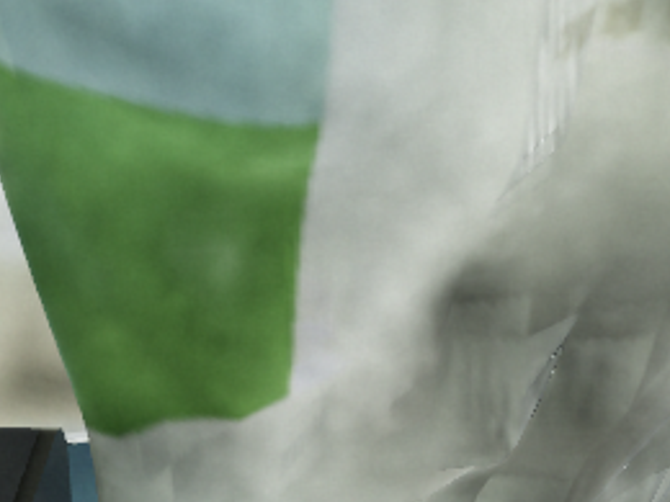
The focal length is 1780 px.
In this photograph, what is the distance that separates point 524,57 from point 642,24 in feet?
0.04

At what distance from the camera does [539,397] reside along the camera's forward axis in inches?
4.68

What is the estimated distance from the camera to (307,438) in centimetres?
12.7

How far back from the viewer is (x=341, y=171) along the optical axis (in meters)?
0.11

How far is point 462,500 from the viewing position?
13.1 cm

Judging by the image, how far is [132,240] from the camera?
11.5 cm

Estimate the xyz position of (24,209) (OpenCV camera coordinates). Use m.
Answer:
(-0.021, -0.003, 0.122)

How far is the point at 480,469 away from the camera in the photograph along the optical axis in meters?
0.13

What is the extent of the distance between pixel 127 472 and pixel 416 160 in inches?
1.59

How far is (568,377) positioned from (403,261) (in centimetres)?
1.6

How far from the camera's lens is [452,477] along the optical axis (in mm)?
123

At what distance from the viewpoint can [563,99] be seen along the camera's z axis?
11.0 cm

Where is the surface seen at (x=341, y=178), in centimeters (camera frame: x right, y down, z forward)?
(0.0, -0.4, 11.1)

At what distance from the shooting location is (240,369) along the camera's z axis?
0.12 meters

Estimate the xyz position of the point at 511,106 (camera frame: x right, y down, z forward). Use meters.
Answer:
(0.010, -0.009, 0.106)

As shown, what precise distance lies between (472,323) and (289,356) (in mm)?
13
